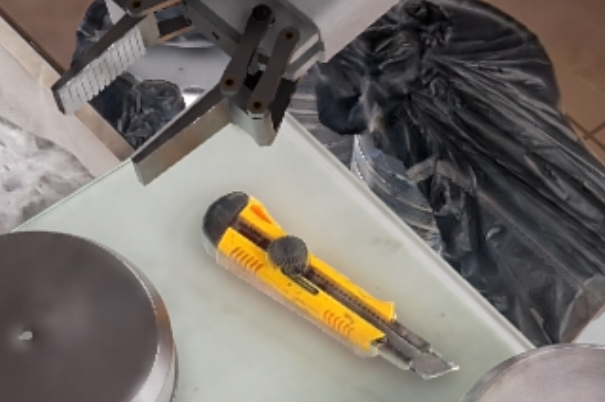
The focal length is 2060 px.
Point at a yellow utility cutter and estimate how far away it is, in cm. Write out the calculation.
Pixel: (224, 228)
Endpoints: (207, 208), (432, 377)
Apparent size = sqrt((432 - 207)^2 + (377 - 208)^2) = 281 px
Real size: about 16.2 cm
Depth = focal length * real size / apparent size = 2060 * 16.2 / 281 = 118.8 cm
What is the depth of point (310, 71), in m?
1.662
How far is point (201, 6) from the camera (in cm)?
107.1
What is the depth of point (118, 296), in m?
1.089
